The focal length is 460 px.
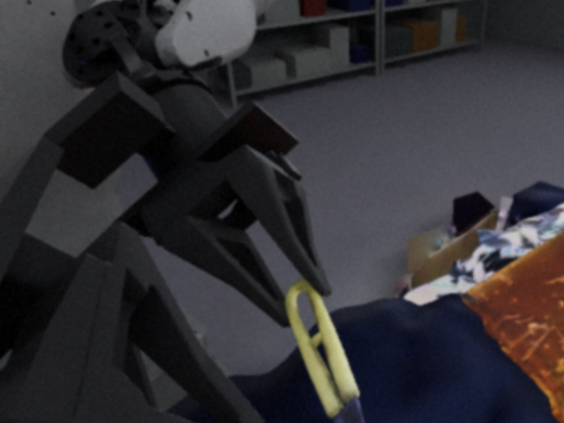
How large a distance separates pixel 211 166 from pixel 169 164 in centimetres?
2.7

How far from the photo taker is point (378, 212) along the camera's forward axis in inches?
77.13

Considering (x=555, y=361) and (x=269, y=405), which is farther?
(x=555, y=361)

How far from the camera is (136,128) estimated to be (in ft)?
0.671

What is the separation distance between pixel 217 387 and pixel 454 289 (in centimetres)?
68.4

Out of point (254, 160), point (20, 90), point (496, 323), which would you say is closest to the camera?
point (254, 160)

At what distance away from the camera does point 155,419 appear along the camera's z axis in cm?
10.9

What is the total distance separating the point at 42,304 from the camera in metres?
0.119

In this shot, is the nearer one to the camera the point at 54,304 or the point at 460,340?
the point at 54,304

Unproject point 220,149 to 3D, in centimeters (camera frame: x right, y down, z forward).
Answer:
(-3.2, -3.7, 26.5)

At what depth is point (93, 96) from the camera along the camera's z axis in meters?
0.207

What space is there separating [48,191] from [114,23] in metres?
0.294

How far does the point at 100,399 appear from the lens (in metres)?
0.094

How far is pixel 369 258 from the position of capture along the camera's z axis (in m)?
1.718

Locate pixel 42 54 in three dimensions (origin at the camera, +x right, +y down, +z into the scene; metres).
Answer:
(-0.232, -0.160, 0.483)

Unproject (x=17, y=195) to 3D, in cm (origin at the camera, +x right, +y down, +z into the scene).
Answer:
(-5.1, -0.4, 10.1)

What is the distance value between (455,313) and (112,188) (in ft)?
1.359

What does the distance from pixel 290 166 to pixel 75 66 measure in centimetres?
15.8

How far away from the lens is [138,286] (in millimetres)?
130

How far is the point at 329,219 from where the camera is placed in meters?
1.956

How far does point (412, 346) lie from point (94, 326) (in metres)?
0.321

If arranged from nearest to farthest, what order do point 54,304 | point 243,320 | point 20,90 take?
point 54,304 → point 20,90 → point 243,320

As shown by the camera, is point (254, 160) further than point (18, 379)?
Yes
